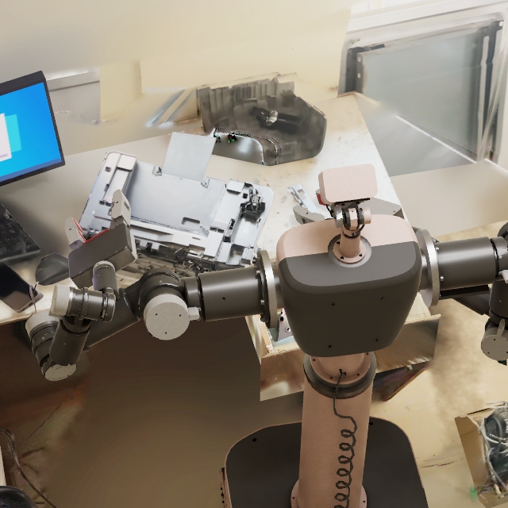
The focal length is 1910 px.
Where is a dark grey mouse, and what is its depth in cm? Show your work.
Position in the image: (50, 264)
Edge pixels: (49, 254), (53, 284)
Size in pixels = sqrt((53 - 49)**2 + (284 - 254)**2) = 30 px
Physical size ~ 7.5 cm
Distance = focal length * physical size / size in pixels = 1910 * 7.5 / 30 = 477.5 cm
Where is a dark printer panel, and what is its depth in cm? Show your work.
Position in the image: (259, 128)
Edge pixels: (204, 131), (326, 114)
Size in pixels = sqrt((326 - 204)**2 + (131 - 114)**2) = 123 px
Physical size ~ 30.9 cm
Distance = focal length * physical size / size in pixels = 1910 * 30.9 / 123 = 479.8 cm
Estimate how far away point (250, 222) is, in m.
4.424
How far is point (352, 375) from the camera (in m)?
4.257
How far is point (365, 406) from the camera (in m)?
4.361
